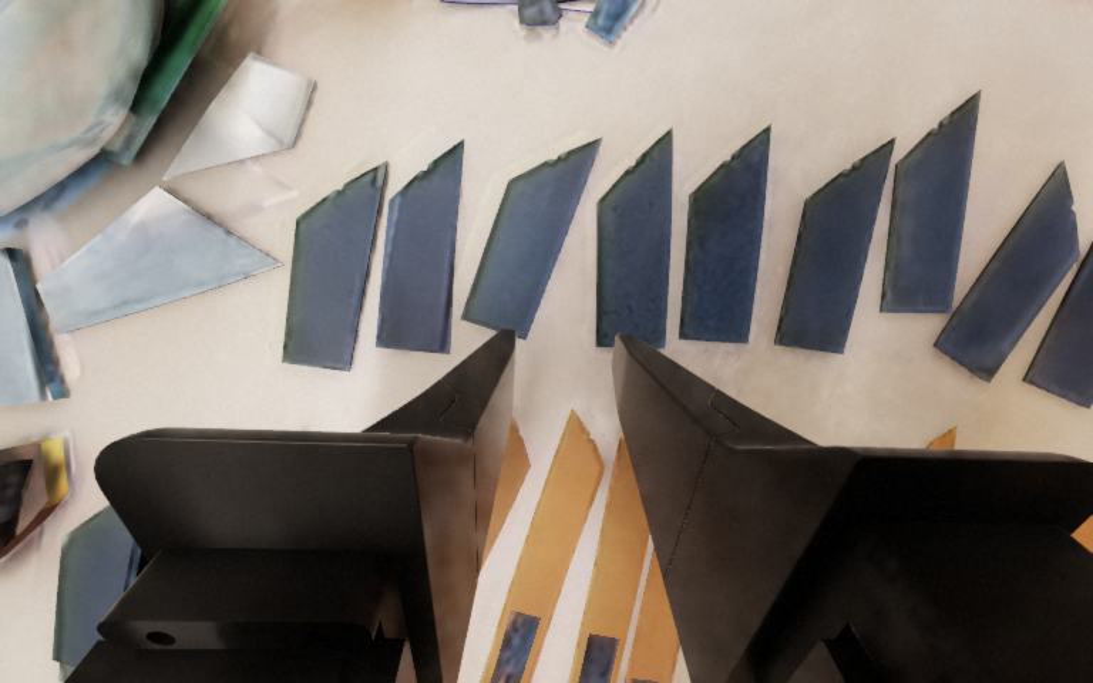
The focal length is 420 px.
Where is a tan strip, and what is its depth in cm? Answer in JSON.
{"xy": [530, 585], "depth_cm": 14.4}
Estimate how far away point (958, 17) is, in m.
0.126
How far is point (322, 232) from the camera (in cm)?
13.3
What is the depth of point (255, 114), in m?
0.129
